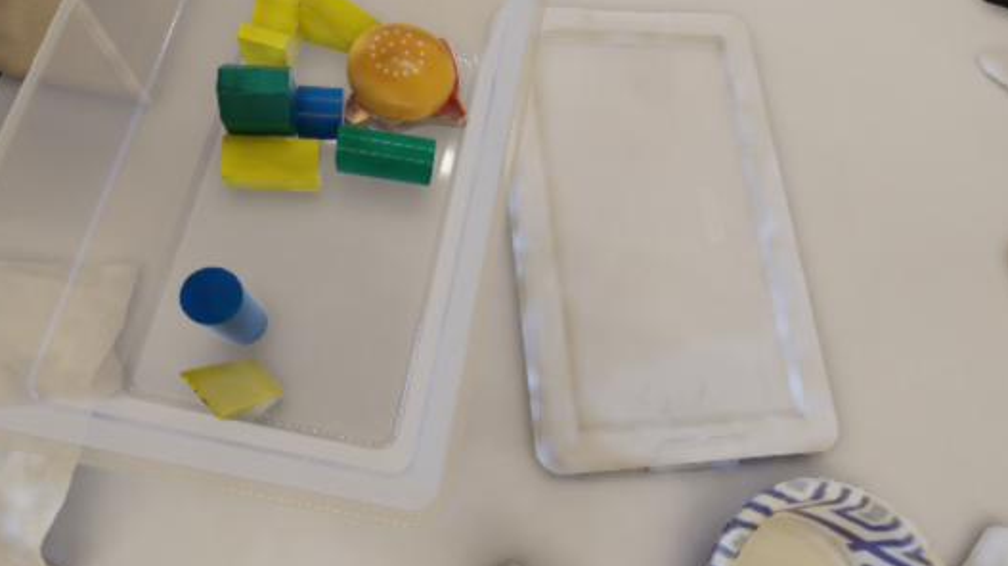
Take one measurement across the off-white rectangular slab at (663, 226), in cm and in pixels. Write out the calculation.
Real size ≈ 33.2 cm
Opposite edges: (640, 13), (690, 471)
Apparent size = √((690 - 640)² + (471 - 13)²) = 461 px
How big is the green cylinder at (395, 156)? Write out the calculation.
Real size ≈ 5.9 cm
Opposite edges: (337, 147), (433, 162)
Apparent size = √((433 - 337)² + (162 - 147)²) = 97 px
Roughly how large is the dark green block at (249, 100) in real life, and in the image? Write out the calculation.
Real size ≈ 4.3 cm
Opposite edges: (218, 100), (294, 100)
Apparent size = 294 - 218 = 76 px
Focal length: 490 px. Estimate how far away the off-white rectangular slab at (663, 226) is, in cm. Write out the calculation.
Distance = focal length · real size / apparent size = 490 · 33.2 / 461 = 35.3 cm
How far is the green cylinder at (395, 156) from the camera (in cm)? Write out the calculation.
Distance = focal length · real size / apparent size = 490 · 5.9 / 97 = 29.8 cm
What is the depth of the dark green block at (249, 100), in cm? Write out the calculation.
Distance = focal length · real size / apparent size = 490 · 4.3 / 76 = 27.7 cm
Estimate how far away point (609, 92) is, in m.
0.357
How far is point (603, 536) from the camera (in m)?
0.298
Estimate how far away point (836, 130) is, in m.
0.384
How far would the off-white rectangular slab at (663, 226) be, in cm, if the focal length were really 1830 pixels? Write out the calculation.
Distance = focal length · real size / apparent size = 1830 · 33.2 / 461 = 131.8 cm
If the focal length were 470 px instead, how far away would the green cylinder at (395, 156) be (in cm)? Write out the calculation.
Distance = focal length · real size / apparent size = 470 · 5.9 / 97 = 28.6 cm
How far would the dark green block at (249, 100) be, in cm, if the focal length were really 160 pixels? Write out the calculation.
Distance = focal length · real size / apparent size = 160 · 4.3 / 76 = 9.1 cm
